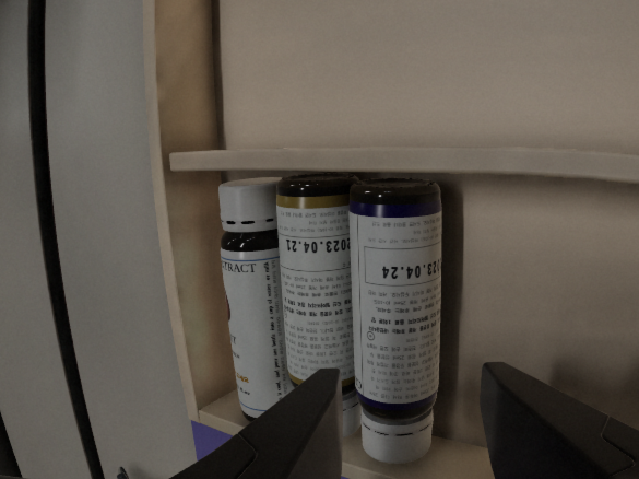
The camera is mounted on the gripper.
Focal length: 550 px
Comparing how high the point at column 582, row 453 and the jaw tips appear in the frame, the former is lower.
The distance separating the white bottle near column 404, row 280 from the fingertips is 0.033 meters.
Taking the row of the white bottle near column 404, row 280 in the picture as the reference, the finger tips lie below it.
